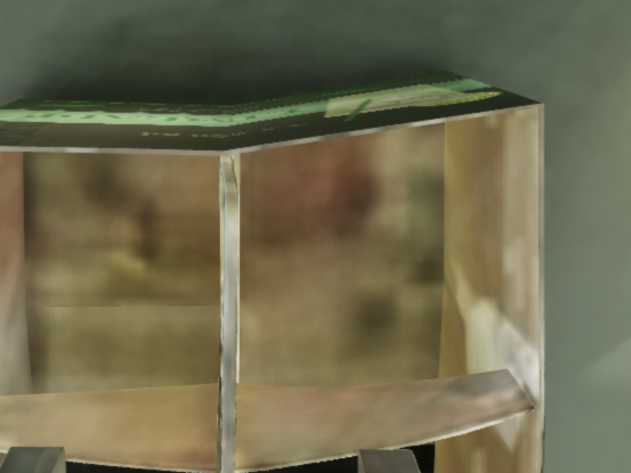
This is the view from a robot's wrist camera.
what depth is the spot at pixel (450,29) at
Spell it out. three hundred forty-two millimetres
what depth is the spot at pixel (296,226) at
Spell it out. three hundred forty-seven millimetres
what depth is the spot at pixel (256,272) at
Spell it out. three hundred forty-nine millimetres
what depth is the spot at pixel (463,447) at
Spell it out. three hundred fourteen millimetres
